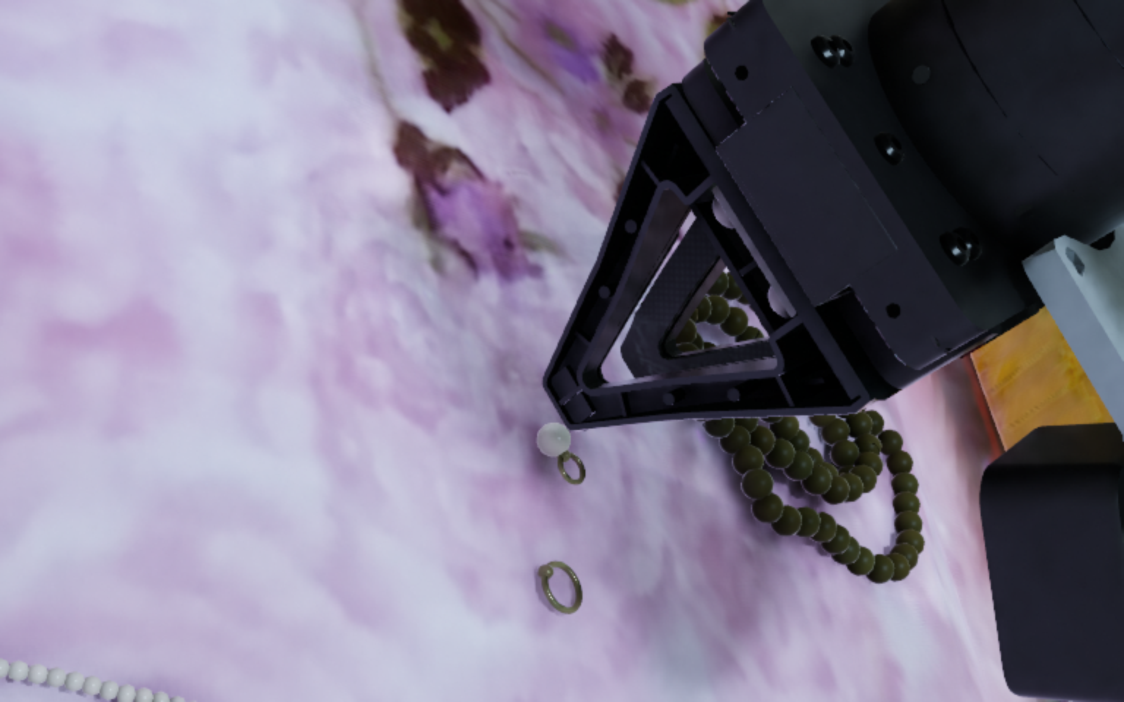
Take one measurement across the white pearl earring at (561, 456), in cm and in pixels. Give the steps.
Actual span ≈ 1.6 cm
Edge pixels: (546, 424), (576, 485)
Span in the image = √((576 − 546)² + (485 − 424)²) = 68 px
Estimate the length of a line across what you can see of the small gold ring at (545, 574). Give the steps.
Actual span ≈ 1.2 cm
Edge pixels: (553, 561), (570, 614)
Span in the image = √((570 − 553)² + (614 − 561)²) = 56 px
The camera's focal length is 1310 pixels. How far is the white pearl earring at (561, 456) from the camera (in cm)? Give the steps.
Distance from the camera = focal length × actual span ÷ span in the image = 1310 × 1.6 ÷ 68 = 30.8 cm
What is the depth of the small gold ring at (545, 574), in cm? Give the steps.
Distance from the camera = focal length × actual span ÷ span in the image = 1310 × 1.2 ÷ 56 = 28.1 cm
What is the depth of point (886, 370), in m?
0.225
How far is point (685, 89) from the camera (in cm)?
23.2
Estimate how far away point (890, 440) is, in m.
0.423
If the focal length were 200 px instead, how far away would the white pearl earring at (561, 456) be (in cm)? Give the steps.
Distance from the camera = focal length × actual span ÷ span in the image = 200 × 1.6 ÷ 68 = 4.7 cm
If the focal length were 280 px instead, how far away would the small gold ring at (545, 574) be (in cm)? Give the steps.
Distance from the camera = focal length × actual span ÷ span in the image = 280 × 1.2 ÷ 56 = 6.0 cm
